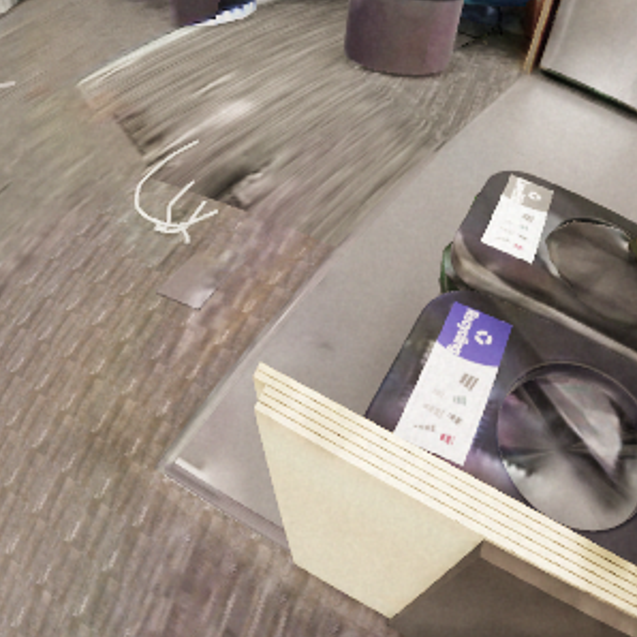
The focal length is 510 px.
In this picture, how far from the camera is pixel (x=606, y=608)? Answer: 29.5 cm
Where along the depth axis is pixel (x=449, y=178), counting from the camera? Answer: 164.5 cm
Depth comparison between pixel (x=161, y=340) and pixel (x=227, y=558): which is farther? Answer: pixel (x=161, y=340)
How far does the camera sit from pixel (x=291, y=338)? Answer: 120.4 cm
